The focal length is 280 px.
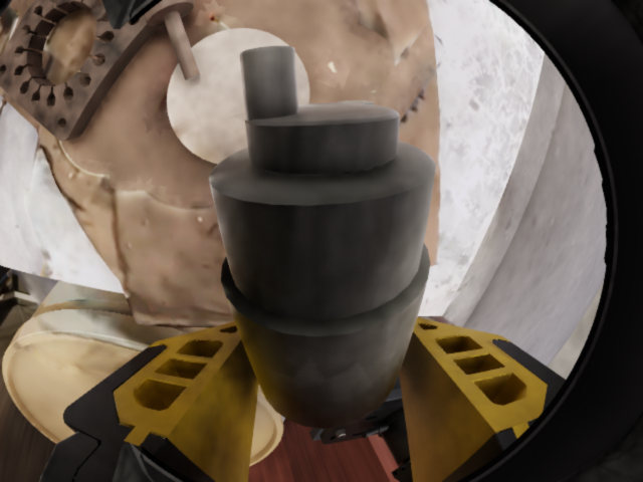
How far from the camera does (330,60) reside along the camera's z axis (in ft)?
0.394

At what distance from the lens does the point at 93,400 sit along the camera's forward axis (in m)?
0.037

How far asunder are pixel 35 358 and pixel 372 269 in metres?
0.303

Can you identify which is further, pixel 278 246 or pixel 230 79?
pixel 230 79

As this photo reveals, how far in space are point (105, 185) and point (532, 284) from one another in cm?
200.4

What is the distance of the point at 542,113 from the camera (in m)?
0.856

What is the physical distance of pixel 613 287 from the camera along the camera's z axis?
0.009m

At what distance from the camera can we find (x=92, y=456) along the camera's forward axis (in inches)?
0.94

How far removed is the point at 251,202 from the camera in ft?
0.121

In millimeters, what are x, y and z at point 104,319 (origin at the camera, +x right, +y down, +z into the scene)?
(-165, 60, 165)

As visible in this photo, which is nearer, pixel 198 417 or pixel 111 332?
pixel 198 417

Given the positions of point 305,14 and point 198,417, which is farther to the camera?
point 305,14

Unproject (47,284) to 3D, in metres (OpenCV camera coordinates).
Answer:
(-0.763, 0.122, 0.512)

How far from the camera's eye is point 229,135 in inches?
4.59

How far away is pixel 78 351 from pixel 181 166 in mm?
185

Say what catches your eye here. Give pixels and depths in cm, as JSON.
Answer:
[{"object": "dark grey solenoid", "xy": [314, 324], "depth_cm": 4.7}, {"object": "brown square metal stator", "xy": [80, 95], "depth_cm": 7.8}]

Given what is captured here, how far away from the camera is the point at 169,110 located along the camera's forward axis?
10.3cm
